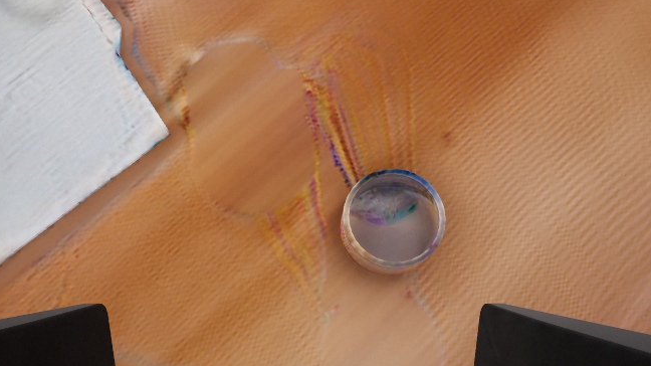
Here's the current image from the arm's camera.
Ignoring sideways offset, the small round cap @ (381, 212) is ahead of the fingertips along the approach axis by 8.2 cm.
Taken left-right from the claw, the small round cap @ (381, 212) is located 2.2 cm right.
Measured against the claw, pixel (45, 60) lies left.
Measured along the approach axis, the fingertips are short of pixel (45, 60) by 10.7 cm.
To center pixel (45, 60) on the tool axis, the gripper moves 7.8 cm left and 3.2 cm up.
